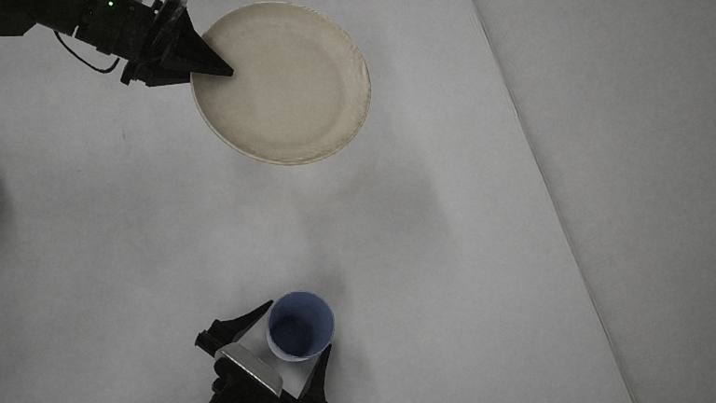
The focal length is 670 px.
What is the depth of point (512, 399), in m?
0.898
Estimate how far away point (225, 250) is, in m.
0.884
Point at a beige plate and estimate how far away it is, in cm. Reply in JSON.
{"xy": [289, 48], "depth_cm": 75.4}
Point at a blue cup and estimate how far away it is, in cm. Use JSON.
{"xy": [298, 327], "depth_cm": 86.6}
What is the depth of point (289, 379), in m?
0.845
